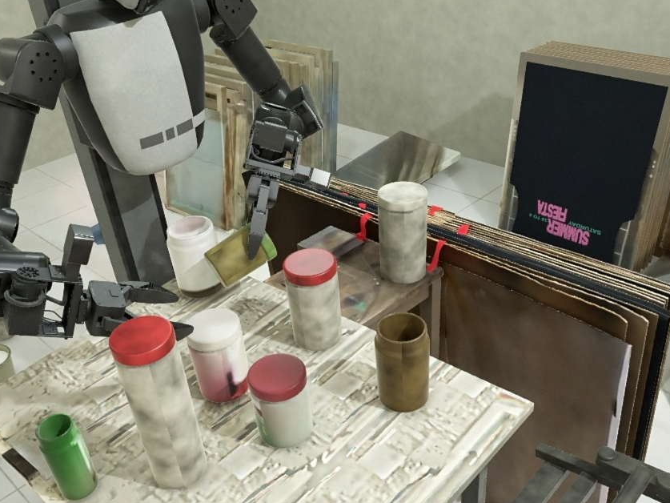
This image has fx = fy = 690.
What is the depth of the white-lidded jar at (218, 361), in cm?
118.4
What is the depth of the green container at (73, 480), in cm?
107.8
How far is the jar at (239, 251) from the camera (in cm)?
133.1
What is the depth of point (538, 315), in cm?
141.9
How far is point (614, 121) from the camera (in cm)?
257.9
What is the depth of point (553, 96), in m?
2.727
